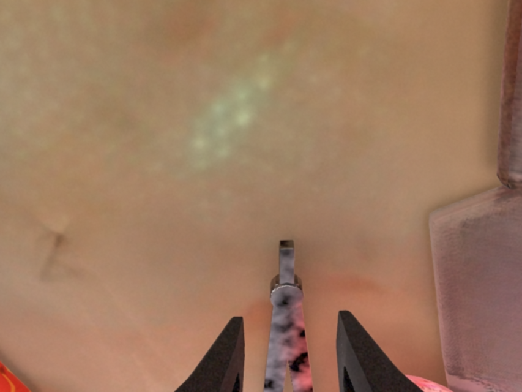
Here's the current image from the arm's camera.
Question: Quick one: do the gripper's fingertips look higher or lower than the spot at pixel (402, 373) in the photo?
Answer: Higher.

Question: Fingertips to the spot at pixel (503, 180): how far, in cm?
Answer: 7.4

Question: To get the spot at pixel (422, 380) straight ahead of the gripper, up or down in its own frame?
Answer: down

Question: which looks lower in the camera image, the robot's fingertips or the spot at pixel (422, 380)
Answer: The spot at pixel (422, 380).

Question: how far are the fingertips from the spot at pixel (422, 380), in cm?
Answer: 6.2

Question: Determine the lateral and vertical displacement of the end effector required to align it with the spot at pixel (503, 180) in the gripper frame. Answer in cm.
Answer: 5.9 right, 4.1 up

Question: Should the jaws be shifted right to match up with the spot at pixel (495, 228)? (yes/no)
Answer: Yes.

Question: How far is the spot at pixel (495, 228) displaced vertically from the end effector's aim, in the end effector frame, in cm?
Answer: 2.2 up

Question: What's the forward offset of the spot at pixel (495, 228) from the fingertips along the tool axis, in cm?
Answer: 2.1

